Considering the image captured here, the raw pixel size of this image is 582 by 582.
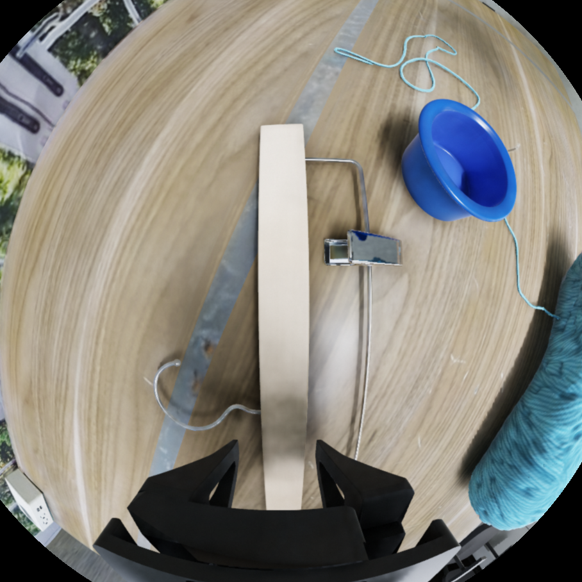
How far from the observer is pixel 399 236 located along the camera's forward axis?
0.145m

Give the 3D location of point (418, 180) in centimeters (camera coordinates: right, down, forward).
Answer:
(7.9, -6.6, 12.4)

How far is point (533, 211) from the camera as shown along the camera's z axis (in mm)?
148

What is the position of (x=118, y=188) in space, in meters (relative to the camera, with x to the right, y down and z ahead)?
(-0.127, -0.075, 0.137)

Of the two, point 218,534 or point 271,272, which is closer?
point 218,534

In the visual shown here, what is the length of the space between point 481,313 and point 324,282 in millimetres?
132

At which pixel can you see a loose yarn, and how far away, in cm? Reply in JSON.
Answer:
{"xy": [432, 83], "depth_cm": 13.7}

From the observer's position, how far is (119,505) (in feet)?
0.490

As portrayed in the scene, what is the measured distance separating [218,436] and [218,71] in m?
0.283

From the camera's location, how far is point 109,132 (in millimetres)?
133

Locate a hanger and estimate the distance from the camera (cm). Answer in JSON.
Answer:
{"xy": [289, 229], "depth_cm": 12.7}

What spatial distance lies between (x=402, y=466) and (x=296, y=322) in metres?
0.163

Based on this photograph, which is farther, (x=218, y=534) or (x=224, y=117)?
(x=224, y=117)

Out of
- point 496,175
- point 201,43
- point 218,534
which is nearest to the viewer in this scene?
point 218,534

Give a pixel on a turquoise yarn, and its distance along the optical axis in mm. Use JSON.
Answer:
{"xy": [500, 445], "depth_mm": 129}

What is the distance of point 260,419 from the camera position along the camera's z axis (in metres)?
0.147

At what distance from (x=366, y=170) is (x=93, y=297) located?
0.707ft

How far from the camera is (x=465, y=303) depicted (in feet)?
0.487

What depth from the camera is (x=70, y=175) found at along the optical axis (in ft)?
0.438

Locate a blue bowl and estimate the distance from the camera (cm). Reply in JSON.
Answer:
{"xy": [473, 179], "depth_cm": 13.5}

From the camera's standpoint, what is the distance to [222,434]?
0.483ft
